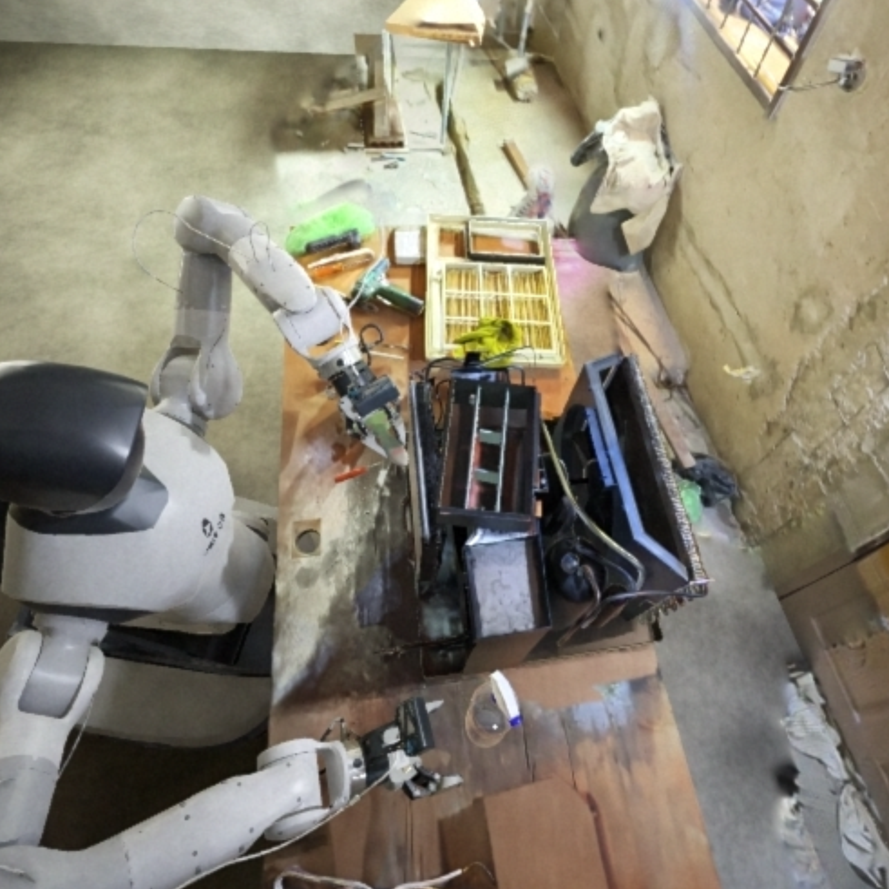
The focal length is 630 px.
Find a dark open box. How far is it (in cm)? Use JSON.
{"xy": [498, 437], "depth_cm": 109.0}
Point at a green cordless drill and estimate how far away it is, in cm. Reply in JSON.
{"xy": [372, 283], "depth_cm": 172.5}
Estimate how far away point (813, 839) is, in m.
1.78
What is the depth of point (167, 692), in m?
1.49
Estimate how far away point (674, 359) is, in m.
2.73
